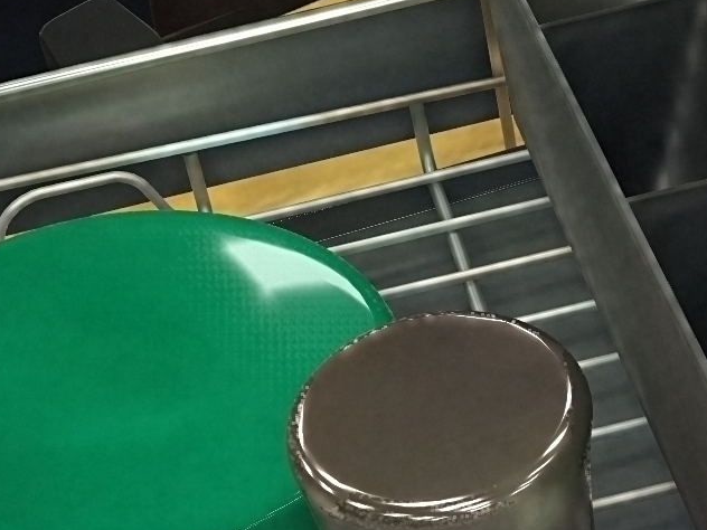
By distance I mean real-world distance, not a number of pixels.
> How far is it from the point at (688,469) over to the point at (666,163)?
5.3in
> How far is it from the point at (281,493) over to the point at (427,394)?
3.2in
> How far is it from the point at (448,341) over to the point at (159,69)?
9.1in
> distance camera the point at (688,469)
19.5in
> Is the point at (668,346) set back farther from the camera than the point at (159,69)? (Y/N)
N
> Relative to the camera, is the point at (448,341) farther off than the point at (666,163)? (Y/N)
N
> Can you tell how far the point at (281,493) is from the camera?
21.1in
